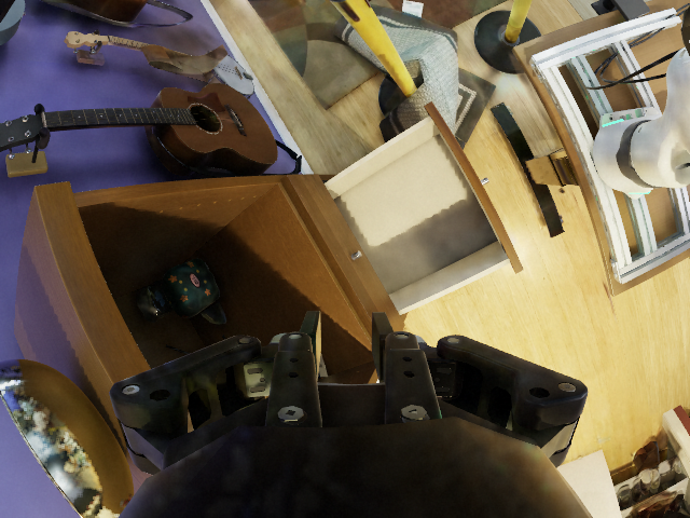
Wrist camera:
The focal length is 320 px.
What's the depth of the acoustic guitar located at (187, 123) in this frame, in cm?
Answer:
Approximately 72.9 cm.
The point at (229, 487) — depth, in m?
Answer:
Approximately 0.019 m.
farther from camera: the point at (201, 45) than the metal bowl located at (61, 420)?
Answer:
Yes.
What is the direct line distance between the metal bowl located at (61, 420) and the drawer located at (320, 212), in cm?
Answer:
Approximately 48.2 cm.
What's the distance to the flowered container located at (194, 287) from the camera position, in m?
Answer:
Approximately 0.553 m.
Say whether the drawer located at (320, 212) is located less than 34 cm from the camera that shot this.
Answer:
No.
